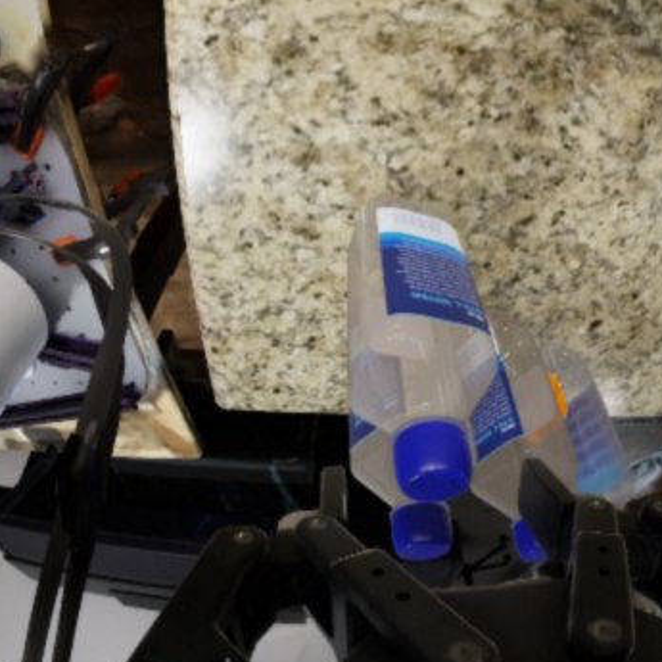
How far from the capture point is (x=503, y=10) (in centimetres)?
19.5

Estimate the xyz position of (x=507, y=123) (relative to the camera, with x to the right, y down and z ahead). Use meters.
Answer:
(0.101, -0.124, 0.240)

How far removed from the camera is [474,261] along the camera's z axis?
0.308 meters

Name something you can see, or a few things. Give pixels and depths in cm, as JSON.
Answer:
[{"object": "clear bottle", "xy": [409, 331], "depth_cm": 18.1}]

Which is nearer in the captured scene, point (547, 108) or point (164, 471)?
point (547, 108)

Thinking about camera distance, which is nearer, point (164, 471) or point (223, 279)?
point (223, 279)

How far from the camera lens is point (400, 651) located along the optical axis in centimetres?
6.4

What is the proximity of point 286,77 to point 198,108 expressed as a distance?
0.054 m

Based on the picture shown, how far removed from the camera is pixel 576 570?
0.076 meters

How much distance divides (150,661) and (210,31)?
0.266 meters

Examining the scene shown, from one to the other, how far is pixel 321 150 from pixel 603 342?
28.4 cm

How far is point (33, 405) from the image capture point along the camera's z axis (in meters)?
0.553

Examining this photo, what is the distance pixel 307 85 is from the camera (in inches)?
9.15

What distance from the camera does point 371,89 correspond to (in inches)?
9.16

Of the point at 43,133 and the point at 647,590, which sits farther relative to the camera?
the point at 43,133

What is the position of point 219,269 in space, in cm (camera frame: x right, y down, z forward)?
(-7.8, -4.4, 31.8)

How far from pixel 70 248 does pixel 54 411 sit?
0.265m

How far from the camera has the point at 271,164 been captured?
0.871 feet
